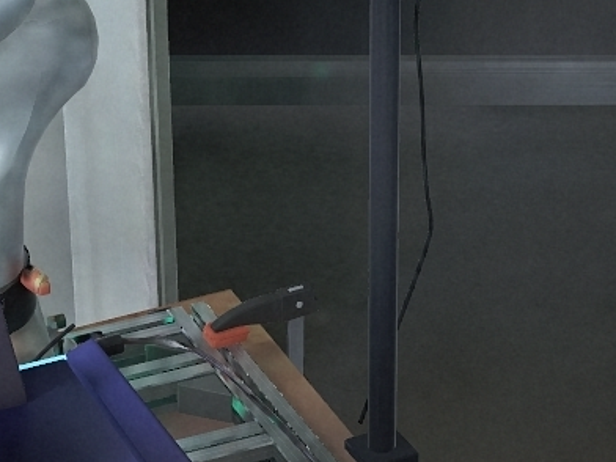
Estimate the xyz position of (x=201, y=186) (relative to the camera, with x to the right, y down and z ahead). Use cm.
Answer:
(-15.5, -6.5, 460.4)

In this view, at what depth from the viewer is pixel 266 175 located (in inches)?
182.24

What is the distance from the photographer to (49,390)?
2.37m

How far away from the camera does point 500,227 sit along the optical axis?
4.50 m

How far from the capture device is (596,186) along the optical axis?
180.69 inches

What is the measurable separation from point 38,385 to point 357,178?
7.427 feet

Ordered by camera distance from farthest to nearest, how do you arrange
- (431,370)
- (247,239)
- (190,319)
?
1. (247,239)
2. (431,370)
3. (190,319)

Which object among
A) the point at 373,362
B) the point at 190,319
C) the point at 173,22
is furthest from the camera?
the point at 173,22

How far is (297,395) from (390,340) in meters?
0.18

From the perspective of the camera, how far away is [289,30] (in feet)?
15.63

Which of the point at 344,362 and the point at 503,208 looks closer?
the point at 344,362

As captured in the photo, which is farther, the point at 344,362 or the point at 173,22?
the point at 173,22

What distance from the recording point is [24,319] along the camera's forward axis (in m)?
2.65

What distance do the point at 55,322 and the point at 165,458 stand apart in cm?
41.4

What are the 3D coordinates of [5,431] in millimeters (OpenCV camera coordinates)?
(-222, 147, 2327)

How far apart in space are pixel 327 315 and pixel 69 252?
2.491 feet

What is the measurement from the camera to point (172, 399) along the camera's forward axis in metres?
2.81

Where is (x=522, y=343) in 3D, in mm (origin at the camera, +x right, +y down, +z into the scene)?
(288, 151, 4240)

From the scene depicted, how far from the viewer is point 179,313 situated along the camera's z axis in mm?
2888

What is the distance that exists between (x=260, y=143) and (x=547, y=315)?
0.62 m

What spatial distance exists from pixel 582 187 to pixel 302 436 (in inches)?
75.74

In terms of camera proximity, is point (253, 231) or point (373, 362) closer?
point (373, 362)

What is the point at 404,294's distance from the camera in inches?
171.16
